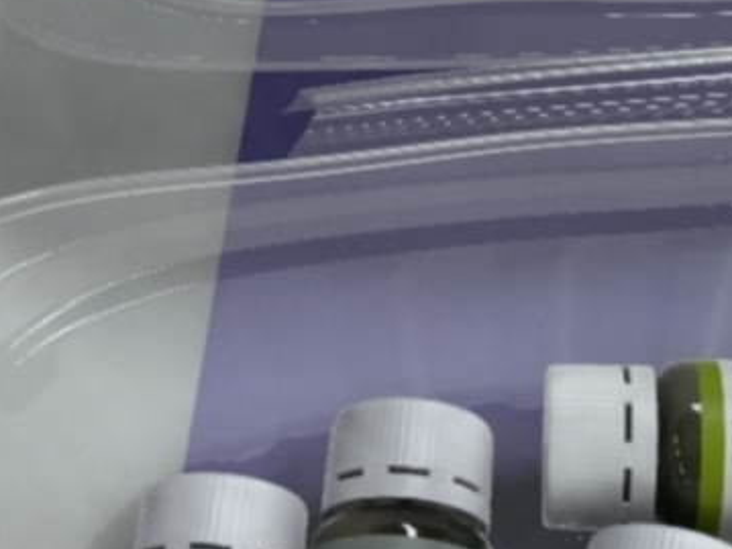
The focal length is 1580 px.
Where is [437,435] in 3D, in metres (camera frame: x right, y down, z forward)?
(0.009, 0.020, 0.197)

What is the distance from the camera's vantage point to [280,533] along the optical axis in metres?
0.20

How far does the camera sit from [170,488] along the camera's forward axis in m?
0.20

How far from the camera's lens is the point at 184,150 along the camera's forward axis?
0.25 m

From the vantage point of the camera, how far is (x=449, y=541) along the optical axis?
0.19 metres

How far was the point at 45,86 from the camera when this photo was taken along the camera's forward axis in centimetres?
26.1

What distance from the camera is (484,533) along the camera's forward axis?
0.659ft

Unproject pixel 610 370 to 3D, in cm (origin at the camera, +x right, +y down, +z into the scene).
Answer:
(3.1, 1.2, 20.1)

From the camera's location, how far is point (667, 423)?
0.637ft

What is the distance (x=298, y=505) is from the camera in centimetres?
20.2

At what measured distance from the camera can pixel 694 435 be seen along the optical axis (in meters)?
0.19
